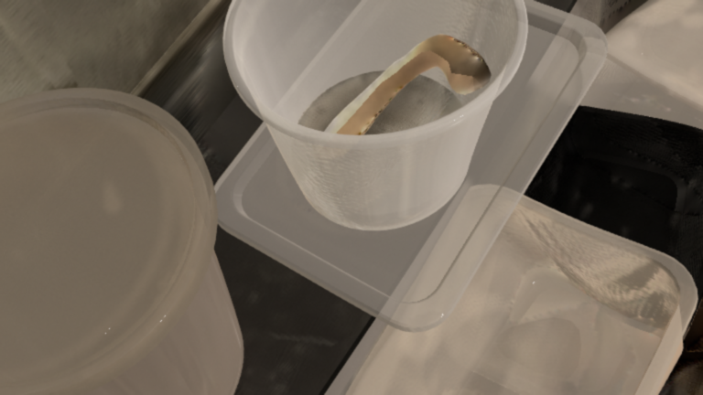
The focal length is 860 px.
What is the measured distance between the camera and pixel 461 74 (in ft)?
1.100

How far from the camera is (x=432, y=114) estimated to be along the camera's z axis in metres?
0.391

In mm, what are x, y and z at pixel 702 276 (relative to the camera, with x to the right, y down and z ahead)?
(176, 40, 432)

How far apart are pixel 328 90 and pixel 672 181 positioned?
212mm

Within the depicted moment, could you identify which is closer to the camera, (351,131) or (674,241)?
(351,131)

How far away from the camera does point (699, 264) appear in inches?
17.18

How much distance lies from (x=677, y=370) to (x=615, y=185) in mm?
109

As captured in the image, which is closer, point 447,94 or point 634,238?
point 447,94

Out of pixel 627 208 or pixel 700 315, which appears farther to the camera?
pixel 627 208

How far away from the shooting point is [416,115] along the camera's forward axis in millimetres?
392

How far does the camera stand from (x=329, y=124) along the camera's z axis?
394 millimetres

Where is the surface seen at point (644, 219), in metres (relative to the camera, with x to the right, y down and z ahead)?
(0.163, 0.012, 0.477)

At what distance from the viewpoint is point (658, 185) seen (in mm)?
485

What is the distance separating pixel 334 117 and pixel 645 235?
0.194m

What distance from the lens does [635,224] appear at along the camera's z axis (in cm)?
47.7

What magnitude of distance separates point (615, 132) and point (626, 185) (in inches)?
1.26

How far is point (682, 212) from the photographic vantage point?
1.548 ft

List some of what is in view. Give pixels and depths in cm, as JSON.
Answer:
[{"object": "light brown curved strips", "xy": [462, 64], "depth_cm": 33.1}]
